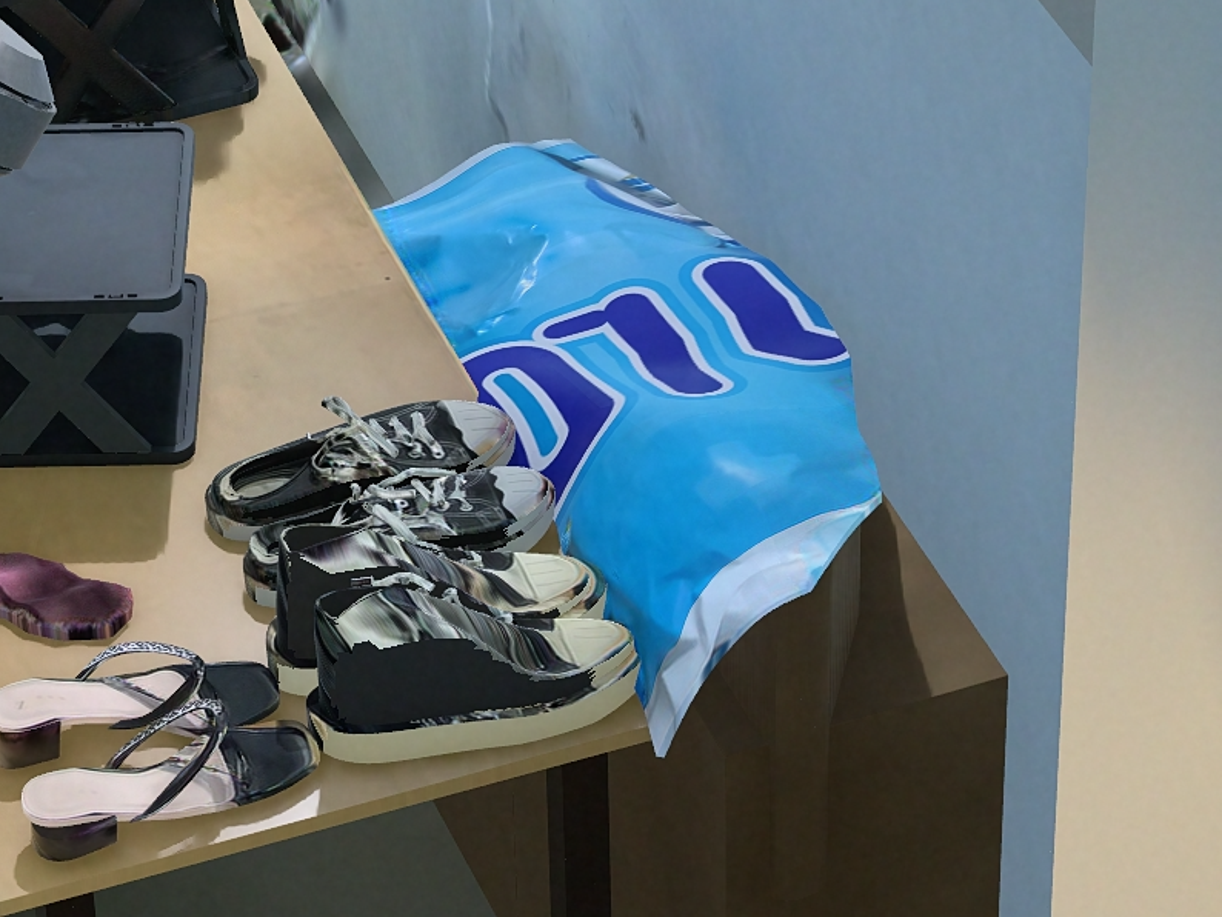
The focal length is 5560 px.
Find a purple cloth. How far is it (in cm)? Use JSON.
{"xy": [53, 594], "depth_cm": 456.2}
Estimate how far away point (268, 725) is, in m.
4.431
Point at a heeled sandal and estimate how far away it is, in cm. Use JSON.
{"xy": [13, 711], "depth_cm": 441.0}
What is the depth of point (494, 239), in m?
5.020
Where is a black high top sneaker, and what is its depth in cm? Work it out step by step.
Location: (376, 648)
Endpoints: (318, 677), (632, 635)
Apparent size = sqrt((632 - 318)^2 + (677 - 635)^2) = 317 px
Actual size: about 26.3 cm
Distance from the camera = focal length * actual size / apparent size = 5560 * 26.3 / 317 = 461.3 cm
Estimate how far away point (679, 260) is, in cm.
486.9
